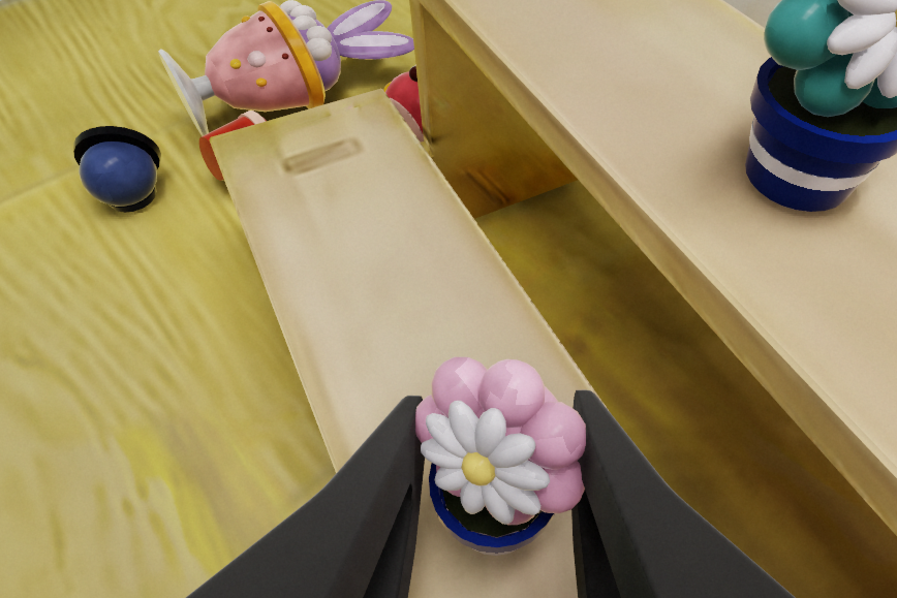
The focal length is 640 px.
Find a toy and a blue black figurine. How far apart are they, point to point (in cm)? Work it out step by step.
Toy: at (475, 414), depth ≈ 9.6 cm
Blue black figurine: at (118, 162), depth ≈ 23.8 cm
Offset across the image ≈ 15.3 cm
Depth offset = 23.8 - 9.6 = 14.2 cm
Total distance = √(offset across the image² + depth offset²) = √(15.3² + 14.2²) = 20.9 cm
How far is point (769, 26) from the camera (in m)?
0.09
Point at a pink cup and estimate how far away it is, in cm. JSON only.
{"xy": [254, 66], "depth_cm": 26.6}
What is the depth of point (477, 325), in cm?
16.3
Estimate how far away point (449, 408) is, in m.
0.10
